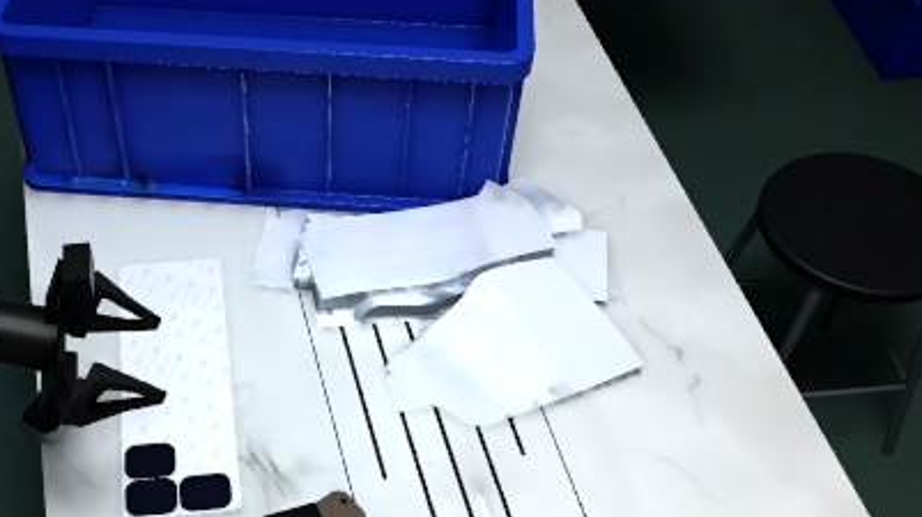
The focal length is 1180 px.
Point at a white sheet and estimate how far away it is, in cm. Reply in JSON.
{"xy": [355, 263], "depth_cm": 133.4}
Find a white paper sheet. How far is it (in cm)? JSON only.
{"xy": [532, 343], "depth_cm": 127.0}
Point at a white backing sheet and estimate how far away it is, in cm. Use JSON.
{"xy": [185, 295], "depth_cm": 134.4}
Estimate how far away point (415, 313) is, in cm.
132.8
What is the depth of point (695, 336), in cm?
131.0
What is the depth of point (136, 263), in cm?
137.8
